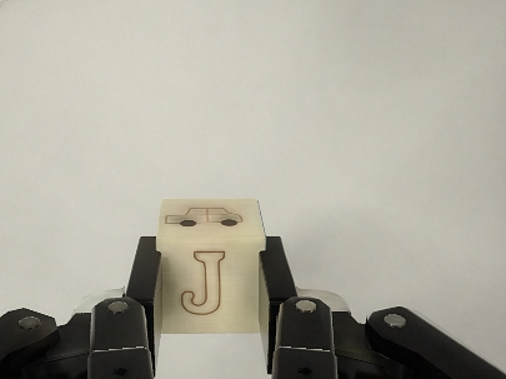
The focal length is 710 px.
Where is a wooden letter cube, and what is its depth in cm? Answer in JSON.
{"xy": [203, 265], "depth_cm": 19.0}
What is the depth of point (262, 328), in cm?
18.1
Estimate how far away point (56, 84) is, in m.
0.288
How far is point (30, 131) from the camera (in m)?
0.294
